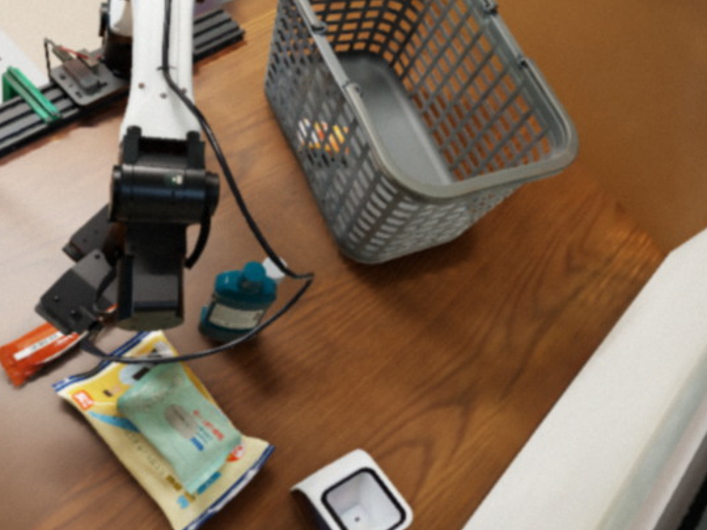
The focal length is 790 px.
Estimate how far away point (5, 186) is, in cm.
98.2
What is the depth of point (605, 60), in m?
1.298
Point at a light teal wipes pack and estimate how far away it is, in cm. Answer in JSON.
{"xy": [193, 456], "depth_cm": 84.5}
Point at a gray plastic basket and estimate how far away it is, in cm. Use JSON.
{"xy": [371, 220], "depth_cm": 113.9}
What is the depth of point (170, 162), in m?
0.655
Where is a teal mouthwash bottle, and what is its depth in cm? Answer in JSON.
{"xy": [245, 304], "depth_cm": 89.3}
